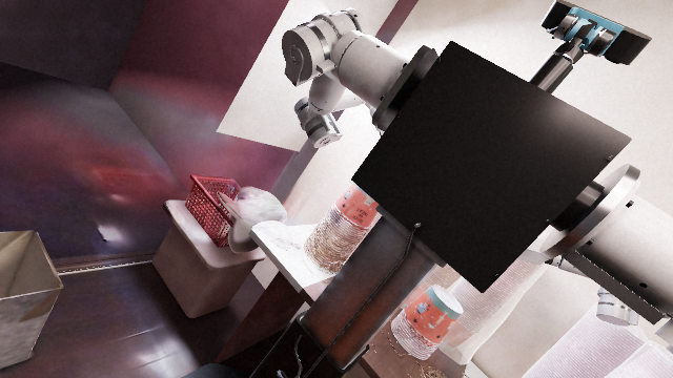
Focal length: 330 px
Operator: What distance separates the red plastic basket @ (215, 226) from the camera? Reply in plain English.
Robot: It's roughly 1.40 metres from the lens.
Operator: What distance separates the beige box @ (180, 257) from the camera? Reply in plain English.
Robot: It's roughly 1.50 metres from the lens.
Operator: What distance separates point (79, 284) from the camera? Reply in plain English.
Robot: It's roughly 1.31 metres from the lens.
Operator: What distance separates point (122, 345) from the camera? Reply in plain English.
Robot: It's roughly 1.21 metres from the lens.
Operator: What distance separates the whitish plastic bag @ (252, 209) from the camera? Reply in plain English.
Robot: It's roughly 1.31 metres from the lens.
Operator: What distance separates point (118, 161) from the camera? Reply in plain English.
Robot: It's roughly 2.12 metres from the lens.
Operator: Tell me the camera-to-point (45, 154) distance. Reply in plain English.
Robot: Maybe 1.78 metres.
